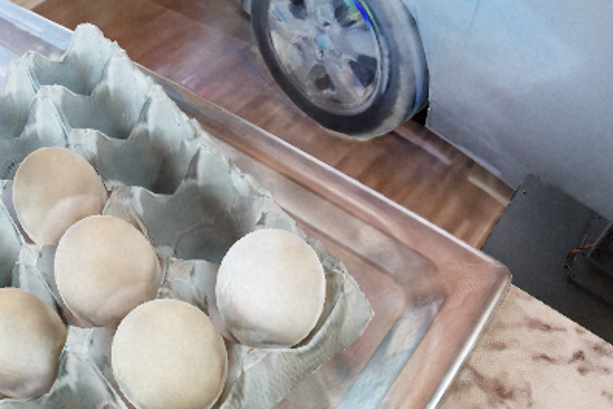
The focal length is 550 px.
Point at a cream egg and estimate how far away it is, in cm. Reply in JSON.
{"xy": [167, 352], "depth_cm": 17.1}
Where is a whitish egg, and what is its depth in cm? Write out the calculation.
Location: (274, 287)
Edges: (217, 288), (325, 288)
Size in the image = 325 - 217 = 108 px
True size ~ 4.1 cm
Depth = focal length * true size / size in the image = 550 * 4.1 / 108 = 20.9 cm
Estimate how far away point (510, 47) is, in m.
0.995
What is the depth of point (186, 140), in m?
0.259
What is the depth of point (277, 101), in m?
1.678
